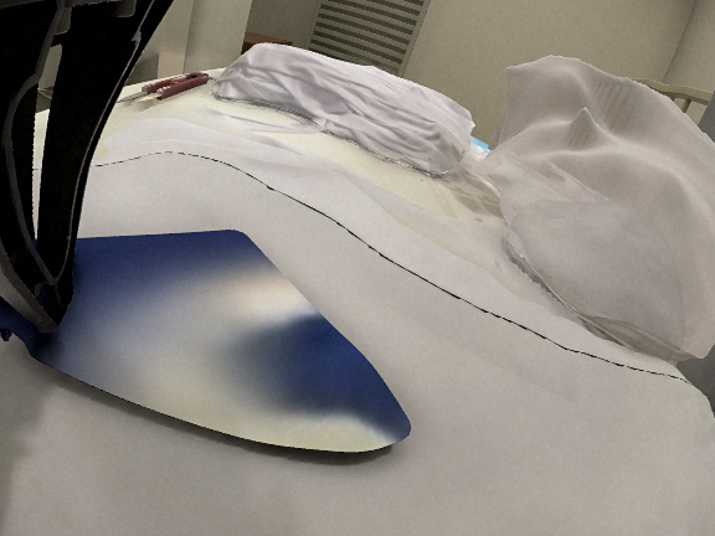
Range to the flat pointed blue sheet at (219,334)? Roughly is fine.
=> Roughly 8 centimetres.
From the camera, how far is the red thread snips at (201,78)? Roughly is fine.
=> Roughly 28 centimetres.
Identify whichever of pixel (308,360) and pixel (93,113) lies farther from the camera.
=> Pixel (308,360).
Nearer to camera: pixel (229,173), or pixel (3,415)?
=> Pixel (3,415).
